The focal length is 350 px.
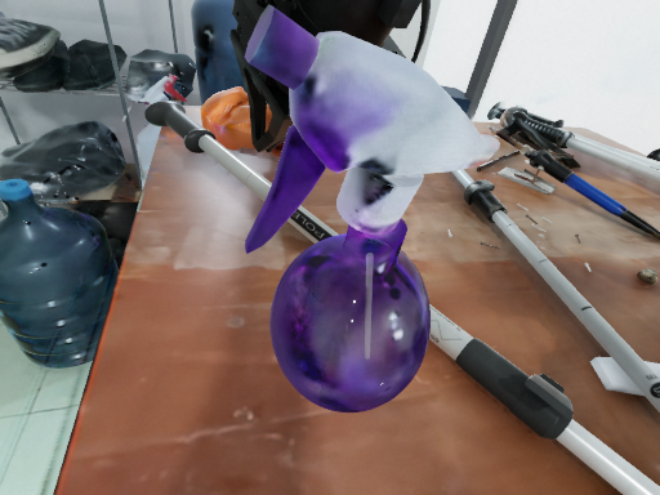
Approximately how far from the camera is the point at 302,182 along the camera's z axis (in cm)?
12.1

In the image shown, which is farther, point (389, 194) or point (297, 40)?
point (389, 194)

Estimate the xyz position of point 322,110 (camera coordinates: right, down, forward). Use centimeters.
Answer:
(-0.2, -4.1, 10.4)

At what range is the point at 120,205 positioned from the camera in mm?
1107

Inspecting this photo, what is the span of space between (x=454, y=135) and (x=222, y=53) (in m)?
0.789

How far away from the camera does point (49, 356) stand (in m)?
0.944

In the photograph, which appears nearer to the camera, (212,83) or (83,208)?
(212,83)

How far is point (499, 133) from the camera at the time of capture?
48.9cm

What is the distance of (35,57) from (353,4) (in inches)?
40.75

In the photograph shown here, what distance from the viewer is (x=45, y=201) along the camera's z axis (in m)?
0.929

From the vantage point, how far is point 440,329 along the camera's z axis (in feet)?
0.726

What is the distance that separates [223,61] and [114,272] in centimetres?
64.8

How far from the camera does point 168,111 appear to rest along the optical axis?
44.6cm

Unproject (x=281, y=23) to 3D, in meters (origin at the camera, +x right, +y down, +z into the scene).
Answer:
(-0.012, -0.057, 0.089)

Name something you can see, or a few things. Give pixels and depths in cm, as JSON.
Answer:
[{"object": "purple spray bottle", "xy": [362, 308], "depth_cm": 15.1}, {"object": "black shoe", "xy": [99, 68], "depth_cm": 94.8}, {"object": "black plastic bag", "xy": [84, 152], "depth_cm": 100.2}, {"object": "silver trekking pole", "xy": [549, 400], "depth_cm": 16.5}]

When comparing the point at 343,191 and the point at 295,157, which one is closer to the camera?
the point at 295,157

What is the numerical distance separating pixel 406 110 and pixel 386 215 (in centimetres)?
4.2

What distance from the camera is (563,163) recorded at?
1.810 ft
